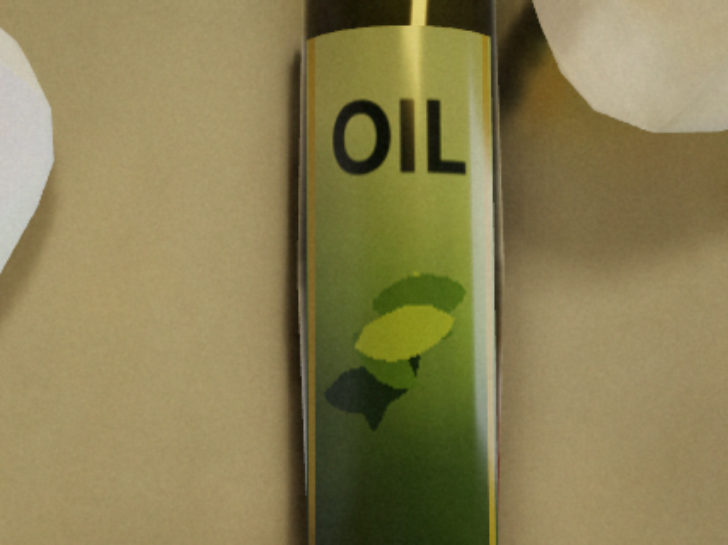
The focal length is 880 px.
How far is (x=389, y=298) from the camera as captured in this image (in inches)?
3.63

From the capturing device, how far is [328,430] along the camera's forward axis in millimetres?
94

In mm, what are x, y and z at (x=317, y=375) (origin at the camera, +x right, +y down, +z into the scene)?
(-5, 11, 95)

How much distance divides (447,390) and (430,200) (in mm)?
20

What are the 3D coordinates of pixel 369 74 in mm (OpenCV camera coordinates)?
(1, -21, 94)

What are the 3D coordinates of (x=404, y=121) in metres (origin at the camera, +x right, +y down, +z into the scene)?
(0.004, -0.016, 0.094)

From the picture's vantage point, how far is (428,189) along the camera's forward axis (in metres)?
0.09

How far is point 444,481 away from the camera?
9.1cm

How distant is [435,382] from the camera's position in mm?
92

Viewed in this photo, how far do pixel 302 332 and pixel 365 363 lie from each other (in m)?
0.01

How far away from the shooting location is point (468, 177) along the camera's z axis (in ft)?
0.31

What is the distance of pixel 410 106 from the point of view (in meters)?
0.09

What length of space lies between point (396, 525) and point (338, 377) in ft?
0.05

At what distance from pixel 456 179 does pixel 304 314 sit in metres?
0.02

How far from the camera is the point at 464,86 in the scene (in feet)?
0.31

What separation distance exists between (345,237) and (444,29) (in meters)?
0.03

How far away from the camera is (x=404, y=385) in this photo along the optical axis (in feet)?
0.30
